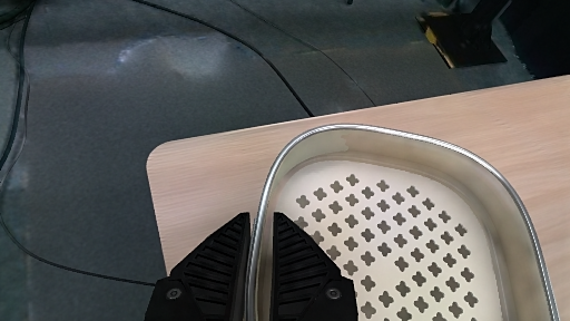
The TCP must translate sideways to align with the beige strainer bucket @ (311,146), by 0.025 m to the right.
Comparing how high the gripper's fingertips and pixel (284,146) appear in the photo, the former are lower.
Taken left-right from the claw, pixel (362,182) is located 0.056 m to the right.
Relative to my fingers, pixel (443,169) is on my right.
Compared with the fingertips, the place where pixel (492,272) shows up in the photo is lower.
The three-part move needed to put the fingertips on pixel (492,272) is 0.124 m to the right, 0.033 m down and 0.012 m forward.
